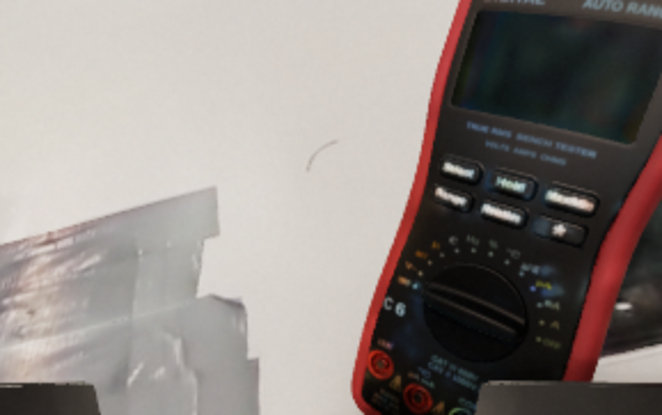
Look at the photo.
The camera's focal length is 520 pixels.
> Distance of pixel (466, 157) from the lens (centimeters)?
18.2 centimeters.
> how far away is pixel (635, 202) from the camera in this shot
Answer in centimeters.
15.8 centimeters.
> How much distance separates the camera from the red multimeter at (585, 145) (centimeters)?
16.4 centimeters.
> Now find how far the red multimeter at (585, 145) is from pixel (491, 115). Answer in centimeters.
3.0 centimeters.
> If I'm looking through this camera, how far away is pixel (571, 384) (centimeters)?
7.3 centimeters.
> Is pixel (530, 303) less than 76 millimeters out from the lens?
No.
